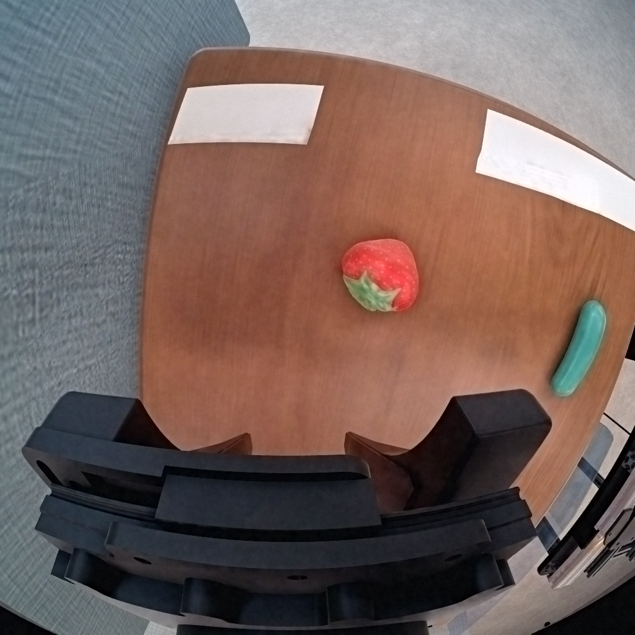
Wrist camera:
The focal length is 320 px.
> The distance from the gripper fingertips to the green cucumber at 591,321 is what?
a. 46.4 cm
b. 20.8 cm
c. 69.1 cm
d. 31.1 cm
b. 20.8 cm
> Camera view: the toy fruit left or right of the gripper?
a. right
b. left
a. right
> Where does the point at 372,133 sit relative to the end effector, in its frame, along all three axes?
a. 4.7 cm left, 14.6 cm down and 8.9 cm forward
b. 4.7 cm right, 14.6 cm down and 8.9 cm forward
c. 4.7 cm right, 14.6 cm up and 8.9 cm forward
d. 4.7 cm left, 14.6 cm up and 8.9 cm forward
c. 4.7 cm right, 14.6 cm up and 8.9 cm forward
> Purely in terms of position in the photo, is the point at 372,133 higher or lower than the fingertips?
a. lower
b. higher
b. higher
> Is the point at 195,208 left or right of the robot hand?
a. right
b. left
b. left
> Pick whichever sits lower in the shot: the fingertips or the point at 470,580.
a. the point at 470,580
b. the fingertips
a. the point at 470,580
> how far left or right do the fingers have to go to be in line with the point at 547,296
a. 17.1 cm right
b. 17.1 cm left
a. 17.1 cm right
